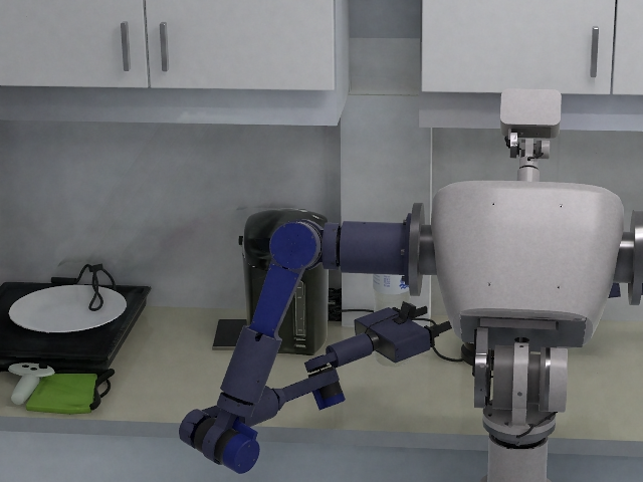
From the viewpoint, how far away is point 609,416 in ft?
10.08

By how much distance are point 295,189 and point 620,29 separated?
0.94 meters

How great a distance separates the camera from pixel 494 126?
3.01 m

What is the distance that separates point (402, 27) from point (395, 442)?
91.2 centimetres

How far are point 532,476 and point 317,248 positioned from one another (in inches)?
21.13

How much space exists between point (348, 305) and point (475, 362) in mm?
1061

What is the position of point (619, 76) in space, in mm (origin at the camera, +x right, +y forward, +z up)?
(589, 2904, 325)

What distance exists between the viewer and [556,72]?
291.5 cm

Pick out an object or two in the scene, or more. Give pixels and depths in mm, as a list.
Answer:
- black looped cord (90, 268): 3560 mm
- white plate (69, 309): 3508 mm

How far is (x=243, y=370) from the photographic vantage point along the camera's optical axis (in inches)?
100.33

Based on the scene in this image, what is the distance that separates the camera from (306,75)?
2.98 metres

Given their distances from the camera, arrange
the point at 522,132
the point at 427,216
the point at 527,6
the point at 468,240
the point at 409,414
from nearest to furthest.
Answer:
the point at 468,240 → the point at 522,132 → the point at 527,6 → the point at 409,414 → the point at 427,216

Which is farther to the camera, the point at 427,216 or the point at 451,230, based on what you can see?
the point at 427,216

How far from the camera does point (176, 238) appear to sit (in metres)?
3.57

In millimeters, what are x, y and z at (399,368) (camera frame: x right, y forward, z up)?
(175, 3300, -286)

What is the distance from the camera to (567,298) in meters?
2.45

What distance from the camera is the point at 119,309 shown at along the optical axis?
11.353 ft

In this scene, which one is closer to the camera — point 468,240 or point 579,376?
point 468,240
